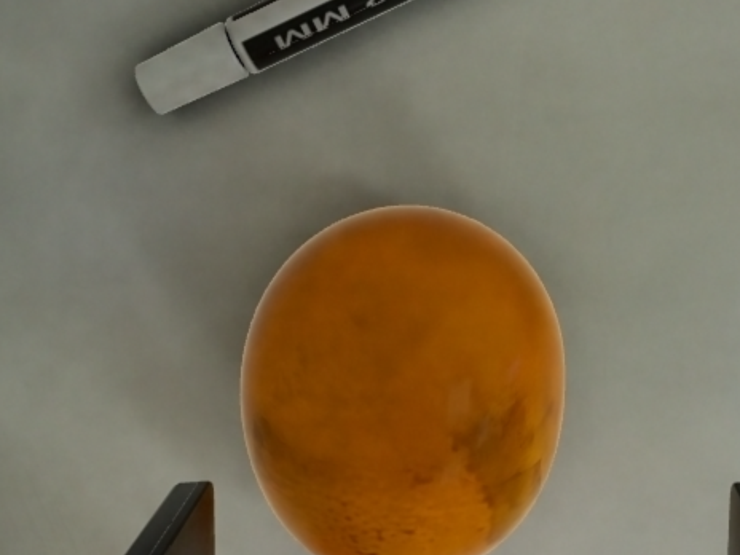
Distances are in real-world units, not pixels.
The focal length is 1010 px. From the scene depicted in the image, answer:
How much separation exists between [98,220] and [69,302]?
2.6 cm

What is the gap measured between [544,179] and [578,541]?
0.109 meters

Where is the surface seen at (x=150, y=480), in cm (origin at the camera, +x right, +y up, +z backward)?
(-6.5, -6.0, -30.9)

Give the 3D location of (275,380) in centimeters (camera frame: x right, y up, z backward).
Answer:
(-2.1, -2.3, -22.6)

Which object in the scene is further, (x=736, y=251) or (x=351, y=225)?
(x=736, y=251)

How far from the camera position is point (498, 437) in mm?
220

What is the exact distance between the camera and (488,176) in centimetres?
28.8

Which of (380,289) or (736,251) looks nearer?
(380,289)

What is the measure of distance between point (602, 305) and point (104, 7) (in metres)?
0.167

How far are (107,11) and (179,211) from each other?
6.0 cm

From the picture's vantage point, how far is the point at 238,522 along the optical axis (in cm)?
30.9

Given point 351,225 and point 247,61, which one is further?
point 247,61

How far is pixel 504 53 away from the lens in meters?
0.282

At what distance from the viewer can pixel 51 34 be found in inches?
11.45

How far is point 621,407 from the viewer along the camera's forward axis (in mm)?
296

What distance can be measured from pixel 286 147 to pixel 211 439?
0.294 ft

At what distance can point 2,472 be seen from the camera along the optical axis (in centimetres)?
31.2

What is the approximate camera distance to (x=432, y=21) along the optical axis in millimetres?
283

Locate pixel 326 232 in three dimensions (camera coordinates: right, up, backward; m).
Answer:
(-0.011, 0.011, -0.247)

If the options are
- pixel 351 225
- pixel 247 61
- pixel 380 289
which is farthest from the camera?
pixel 247 61

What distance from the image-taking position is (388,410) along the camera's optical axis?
0.214 meters

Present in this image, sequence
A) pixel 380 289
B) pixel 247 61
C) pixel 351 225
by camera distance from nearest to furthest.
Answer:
pixel 380 289 < pixel 351 225 < pixel 247 61

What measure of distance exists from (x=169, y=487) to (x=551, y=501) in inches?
4.48
